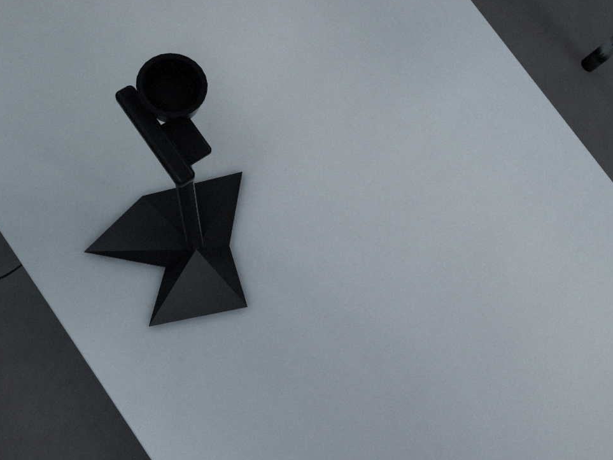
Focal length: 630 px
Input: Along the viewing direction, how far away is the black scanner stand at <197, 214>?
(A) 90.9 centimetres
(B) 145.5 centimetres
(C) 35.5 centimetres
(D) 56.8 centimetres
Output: (D)
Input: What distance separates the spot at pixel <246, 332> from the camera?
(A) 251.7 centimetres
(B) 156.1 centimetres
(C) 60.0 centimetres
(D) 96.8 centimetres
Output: (C)
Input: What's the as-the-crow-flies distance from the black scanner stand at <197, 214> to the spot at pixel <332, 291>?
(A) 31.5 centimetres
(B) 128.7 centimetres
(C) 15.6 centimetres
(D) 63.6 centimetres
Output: (C)
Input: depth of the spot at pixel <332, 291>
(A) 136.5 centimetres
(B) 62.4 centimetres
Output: (B)
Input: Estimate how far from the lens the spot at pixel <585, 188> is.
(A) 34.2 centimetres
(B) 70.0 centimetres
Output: (B)
